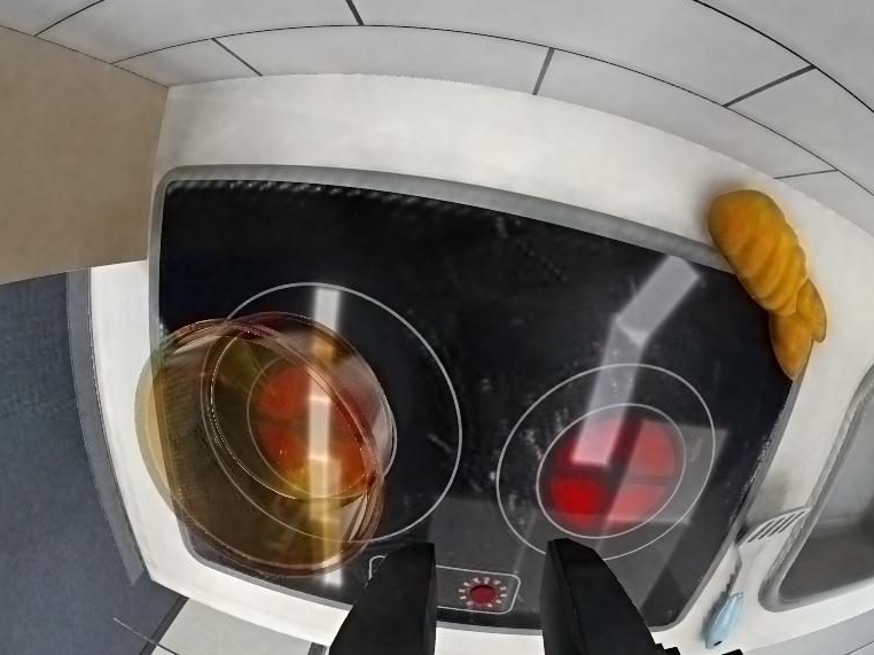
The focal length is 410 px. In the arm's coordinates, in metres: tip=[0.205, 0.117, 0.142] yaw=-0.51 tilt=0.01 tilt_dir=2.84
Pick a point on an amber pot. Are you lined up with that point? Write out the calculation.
Amber pot: pixel (303, 455)
Spot straight below the gripper: (485, 466)
Offset right in the image ≈ -0.069 m
Offset up in the image ≈ 0.003 m
Image right, in the arm's axes = (cos(yaw), sin(yaw)) = (cos(-0.51), sin(-0.51)) = (0.873, -0.488)
Image up, in the arm's axes = (-sin(yaw), cos(yaw)) = (0.488, 0.873)
Move = offset right × image right + offset up × image up = -0.069 × (0.873, -0.488) + 0.003 × (0.488, 0.873) = (-0.059, 0.036) m
Target = tip + move = (0.205, 0.117) + (-0.059, 0.036) = (0.146, 0.153) m
Distance to move = √((-0.059)² + 0.036²) = 0.069 m
Lined up (within 0.02 m)? 0.069 ≥ 0.02, so no
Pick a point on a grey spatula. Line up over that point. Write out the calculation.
Grey spatula: pixel (751, 538)
Spot straight below the gripper: (485, 466)
Offset right in the image ≈ 0.134 m
Offset up in the image ≈ -0.050 m
Image right, in the arm's axes = (cos(yaw), sin(yaw)) = (cos(-0.51), sin(-0.51)) = (0.873, -0.488)
Image up, in the arm's axes = (-sin(yaw), cos(yaw)) = (0.488, 0.873)
Move = offset right × image right + offset up × image up = 0.134 × (0.873, -0.488) + (-0.050) × (0.488, 0.873) = (0.093, -0.109) m
Target = tip + move = (0.205, 0.117) + (0.093, -0.109) = (0.298, 0.008) m
Distance to move = √(0.093² + (-0.109)²) = 0.143 m
Lined up before moving (within 0.02 m)? 0.143 ≥ 0.02, so no
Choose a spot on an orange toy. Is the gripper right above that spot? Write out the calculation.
Orange toy: pixel (781, 281)
Spot straight below the gripper: (485, 466)
Offset right in the image ≈ 0.104 m
Offset up in the image ≈ 0.073 m
Image right, in the arm's axes = (cos(yaw), sin(yaw)) = (cos(-0.51), sin(-0.51)) = (0.873, -0.488)
Image up, in the arm's axes = (-sin(yaw), cos(yaw)) = (0.488, 0.873)
Move = offset right × image right + offset up × image up = 0.104 × (0.873, -0.488) + 0.073 × (0.488, 0.873) = (0.126, 0.013) m
Target = tip + move = (0.205, 0.117) + (0.126, 0.013) = (0.331, 0.130) m
Distance to move = √(0.126² + 0.013²) = 0.127 m
Lined up (within 0.02 m)? 0.127 ≥ 0.02, so no
